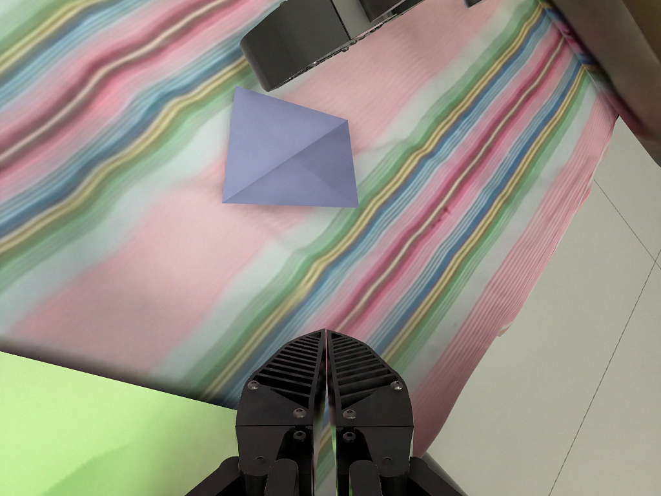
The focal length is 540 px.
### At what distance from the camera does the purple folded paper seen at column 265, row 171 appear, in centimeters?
Depth: 29.1 cm.

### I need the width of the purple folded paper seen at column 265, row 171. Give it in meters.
About 0.070 m.

